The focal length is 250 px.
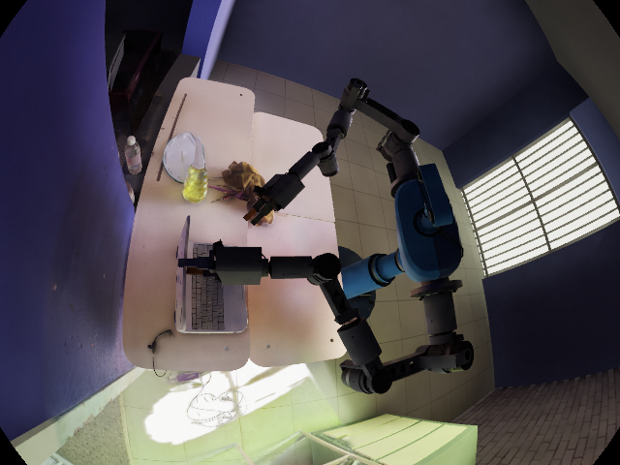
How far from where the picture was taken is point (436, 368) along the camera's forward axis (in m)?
0.573

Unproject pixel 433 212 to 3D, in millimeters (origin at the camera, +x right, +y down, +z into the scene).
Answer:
(260, -42, 486)

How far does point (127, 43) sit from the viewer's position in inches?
44.48

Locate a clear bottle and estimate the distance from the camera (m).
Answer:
(135, 169), 0.805 m

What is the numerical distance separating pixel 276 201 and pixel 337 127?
37.0 centimetres

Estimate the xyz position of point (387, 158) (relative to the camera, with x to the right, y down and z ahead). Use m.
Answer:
(0.307, -0.296, 0.945)

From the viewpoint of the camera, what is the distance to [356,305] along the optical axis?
143.9 centimetres

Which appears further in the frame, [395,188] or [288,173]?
[395,188]

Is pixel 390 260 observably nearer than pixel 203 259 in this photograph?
No

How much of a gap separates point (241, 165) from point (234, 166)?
0.086ft

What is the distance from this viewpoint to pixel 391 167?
0.881m

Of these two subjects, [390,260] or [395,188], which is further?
[390,260]

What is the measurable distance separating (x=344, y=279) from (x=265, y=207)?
73.6 cm

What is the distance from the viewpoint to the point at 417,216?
2.254ft

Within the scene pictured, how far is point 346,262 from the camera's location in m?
1.528

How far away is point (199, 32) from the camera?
42.57 inches

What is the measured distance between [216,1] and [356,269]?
1662mm

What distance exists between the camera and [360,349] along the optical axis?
495 millimetres

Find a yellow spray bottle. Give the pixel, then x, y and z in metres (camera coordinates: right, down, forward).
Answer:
(198,187), at (-0.329, -0.132, 0.684)
